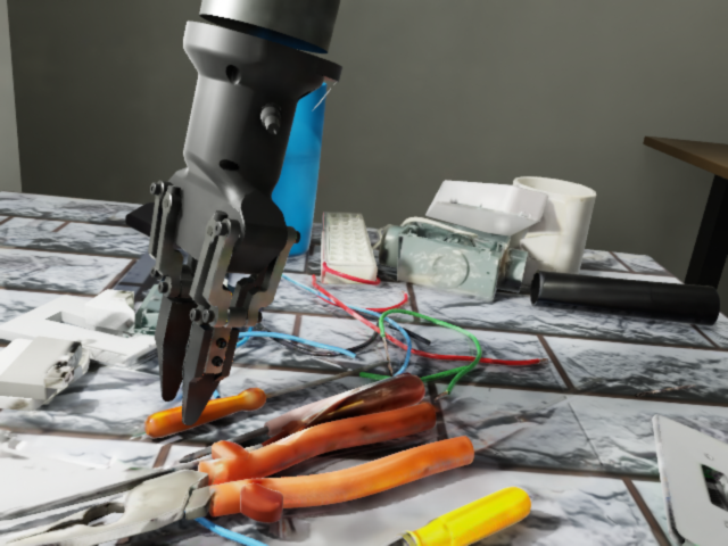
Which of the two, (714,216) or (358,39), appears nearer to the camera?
(714,216)

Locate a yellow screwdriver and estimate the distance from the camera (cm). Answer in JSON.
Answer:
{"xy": [473, 516], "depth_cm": 30.6}

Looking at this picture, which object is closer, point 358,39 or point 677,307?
point 677,307

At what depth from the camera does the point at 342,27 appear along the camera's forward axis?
203.3 centimetres

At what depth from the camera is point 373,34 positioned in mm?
2040

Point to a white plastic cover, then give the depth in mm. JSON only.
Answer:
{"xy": [480, 211], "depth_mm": 618}

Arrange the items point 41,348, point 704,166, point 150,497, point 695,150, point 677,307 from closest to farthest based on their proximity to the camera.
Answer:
point 150,497 < point 41,348 < point 677,307 < point 704,166 < point 695,150

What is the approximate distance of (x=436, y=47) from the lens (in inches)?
80.92

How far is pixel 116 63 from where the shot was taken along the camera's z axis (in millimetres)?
2059

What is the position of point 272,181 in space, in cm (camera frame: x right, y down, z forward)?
(-4.5, -4.5, 32.9)

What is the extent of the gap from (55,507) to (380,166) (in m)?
1.945

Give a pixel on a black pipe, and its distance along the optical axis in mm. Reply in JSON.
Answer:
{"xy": [623, 294], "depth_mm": 582}

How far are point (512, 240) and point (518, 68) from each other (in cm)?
158.3

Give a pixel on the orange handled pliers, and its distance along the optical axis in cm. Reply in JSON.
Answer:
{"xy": [221, 480], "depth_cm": 32.3}

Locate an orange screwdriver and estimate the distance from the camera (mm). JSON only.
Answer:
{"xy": [167, 420], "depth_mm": 360}

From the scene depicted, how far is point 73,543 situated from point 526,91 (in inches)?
80.67

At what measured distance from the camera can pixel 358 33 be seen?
80.27 inches

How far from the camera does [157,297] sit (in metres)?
0.498

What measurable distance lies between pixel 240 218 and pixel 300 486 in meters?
0.129

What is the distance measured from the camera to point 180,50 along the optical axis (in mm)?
2049

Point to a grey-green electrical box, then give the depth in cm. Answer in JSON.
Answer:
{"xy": [473, 270], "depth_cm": 59.9}

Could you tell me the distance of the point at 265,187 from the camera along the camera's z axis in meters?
0.324

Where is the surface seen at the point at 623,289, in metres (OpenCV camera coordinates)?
(0.227, 0.014, 0.584)
